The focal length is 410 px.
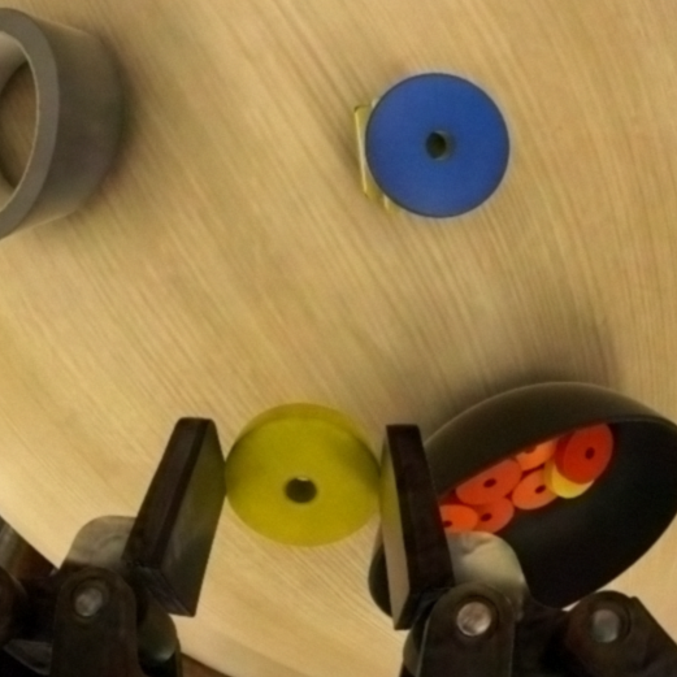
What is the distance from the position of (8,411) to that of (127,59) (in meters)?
0.230

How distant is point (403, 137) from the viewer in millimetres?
89

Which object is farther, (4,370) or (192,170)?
(4,370)

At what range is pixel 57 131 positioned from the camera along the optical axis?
0.323 feet

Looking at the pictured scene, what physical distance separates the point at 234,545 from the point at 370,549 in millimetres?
93

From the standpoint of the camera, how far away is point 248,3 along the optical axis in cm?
11.9

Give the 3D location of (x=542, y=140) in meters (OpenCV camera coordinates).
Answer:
(0.086, -0.081, 0.143)

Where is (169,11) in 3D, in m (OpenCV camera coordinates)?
(-0.069, -0.131, 0.119)

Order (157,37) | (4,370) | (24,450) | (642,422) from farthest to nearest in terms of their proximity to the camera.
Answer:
(24,450) > (4,370) > (642,422) > (157,37)

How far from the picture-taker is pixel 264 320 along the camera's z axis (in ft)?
0.590

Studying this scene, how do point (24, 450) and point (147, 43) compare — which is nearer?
point (147, 43)

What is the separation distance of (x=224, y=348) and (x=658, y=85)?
24.7 cm

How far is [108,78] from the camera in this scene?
0.120 metres

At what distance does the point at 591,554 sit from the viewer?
0.667 ft

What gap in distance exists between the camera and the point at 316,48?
12.9 cm

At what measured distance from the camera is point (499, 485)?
19.5 cm

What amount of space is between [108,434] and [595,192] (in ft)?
0.942
